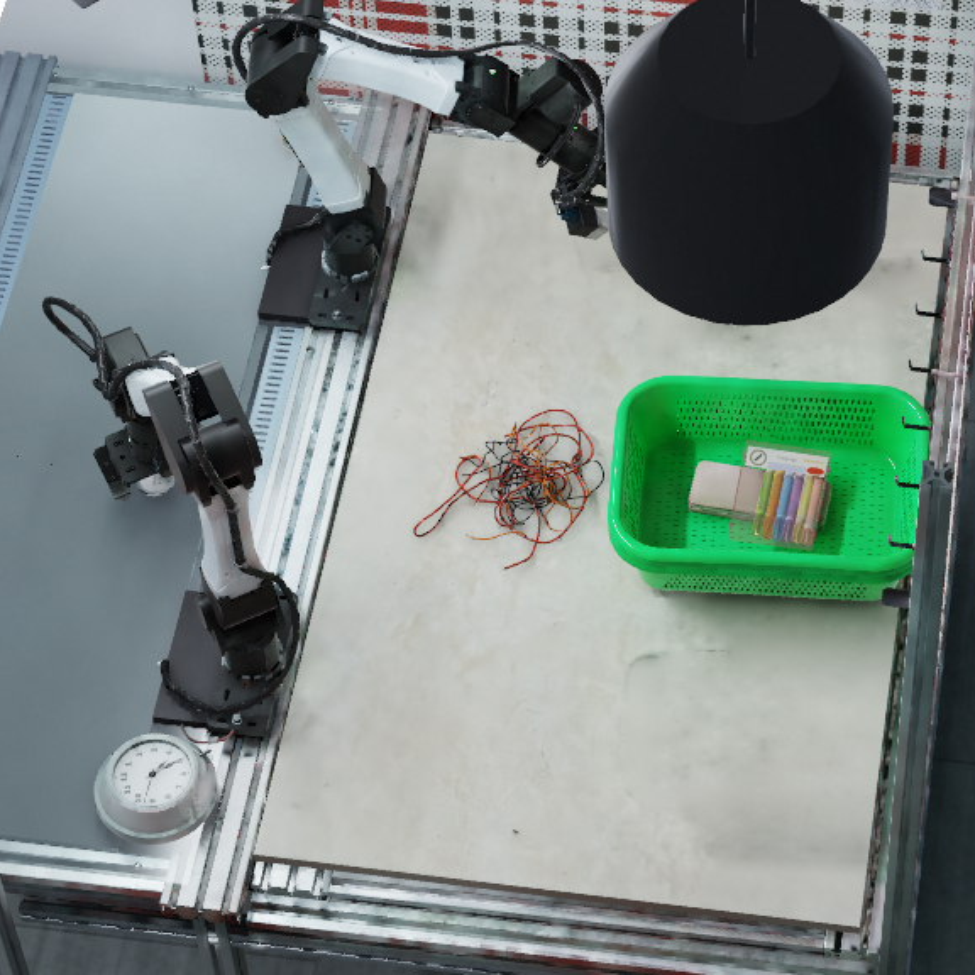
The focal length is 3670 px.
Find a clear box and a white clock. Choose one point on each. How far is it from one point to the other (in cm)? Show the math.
Clear box: at (782, 471), depth ≈ 441.2 cm
White clock: at (129, 796), depth ≈ 416.4 cm
Offset in the image plane ≈ 83.4 cm
Depth offset = 441.2 − 416.4 = 24.8 cm
Straight-line distance = √(offset in the image plane² + depth offset²) = √(83.4² + 24.8²) = 87.0 cm
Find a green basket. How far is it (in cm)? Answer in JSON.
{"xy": [877, 584], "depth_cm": 432.9}
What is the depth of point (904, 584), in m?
4.430
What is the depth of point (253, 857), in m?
4.199
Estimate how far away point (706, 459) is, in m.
4.469
